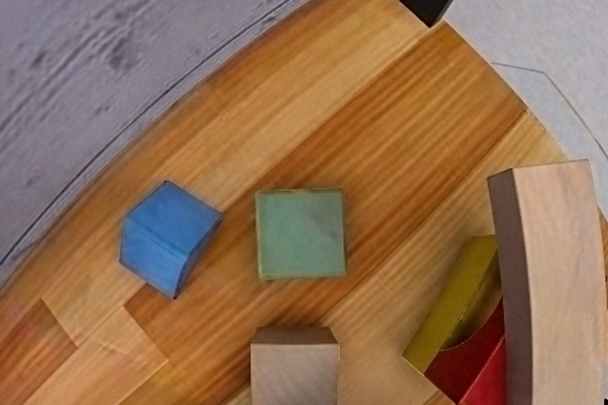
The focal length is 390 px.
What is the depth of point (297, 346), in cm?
12.2
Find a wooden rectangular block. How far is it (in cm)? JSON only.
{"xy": [569, 268], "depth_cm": 8.1}
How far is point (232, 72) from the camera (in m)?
0.161
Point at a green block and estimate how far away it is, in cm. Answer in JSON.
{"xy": [292, 248], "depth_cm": 12.5}
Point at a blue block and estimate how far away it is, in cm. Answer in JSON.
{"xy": [161, 217], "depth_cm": 14.0}
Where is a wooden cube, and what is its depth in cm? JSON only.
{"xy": [290, 366], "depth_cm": 12.2}
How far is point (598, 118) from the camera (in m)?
0.730
